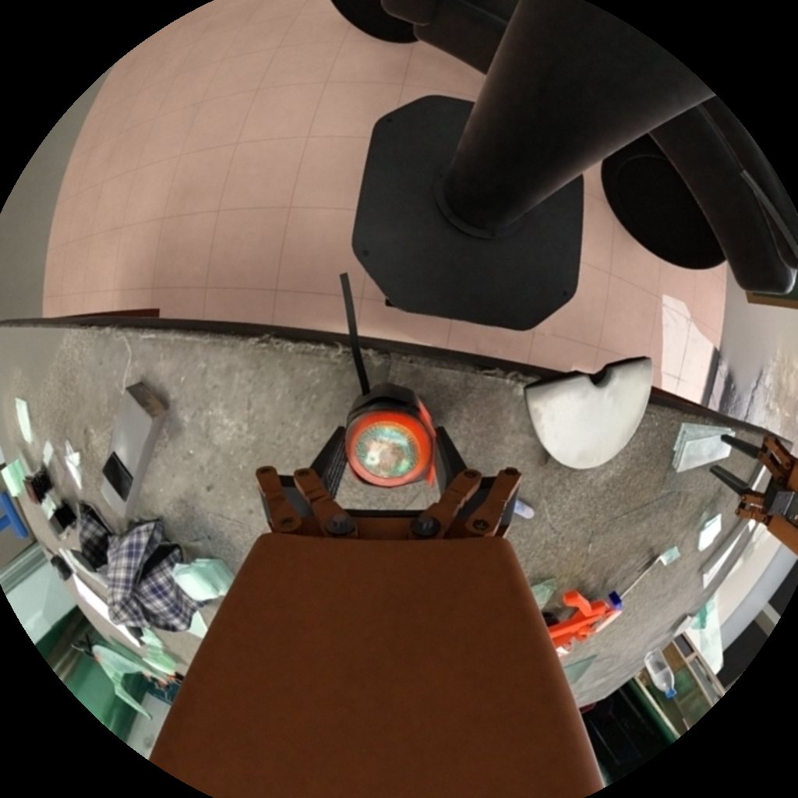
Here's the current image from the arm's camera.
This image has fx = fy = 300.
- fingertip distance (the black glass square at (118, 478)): 32.2 centimeters
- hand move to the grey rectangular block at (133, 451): left 27.2 centimeters; down 3.3 centimeters; forward 1.5 centimeters
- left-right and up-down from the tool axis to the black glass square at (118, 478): left 31.5 centimeters; down 6.9 centimeters
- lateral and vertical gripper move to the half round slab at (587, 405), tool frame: right 17.0 centimeters; up 1.4 centimeters
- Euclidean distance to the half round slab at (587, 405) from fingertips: 17.4 centimeters
